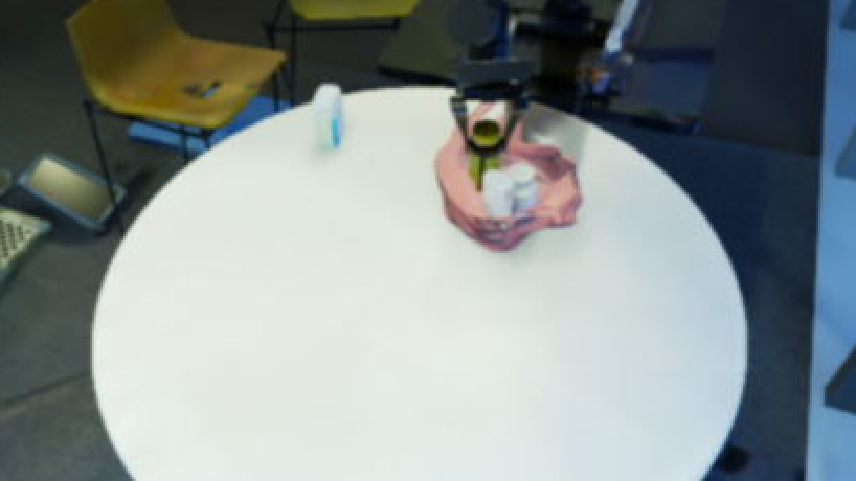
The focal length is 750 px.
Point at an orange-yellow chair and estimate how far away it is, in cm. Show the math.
Pixel: (118, 53)
Endpoints: (91, 2), (196, 137)
Span in the image = sqrt((196 - 91)^2 + (137 - 2)^2) = 171 px
Real span: about 45.4 cm
Depth = focal length * real span / span in the image = 750 * 45.4 / 171 = 199.1 cm
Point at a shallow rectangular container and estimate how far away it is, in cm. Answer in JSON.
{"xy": [101, 210], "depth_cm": 278.6}
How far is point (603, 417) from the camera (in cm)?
90.8
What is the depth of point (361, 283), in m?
1.09
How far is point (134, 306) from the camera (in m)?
1.11
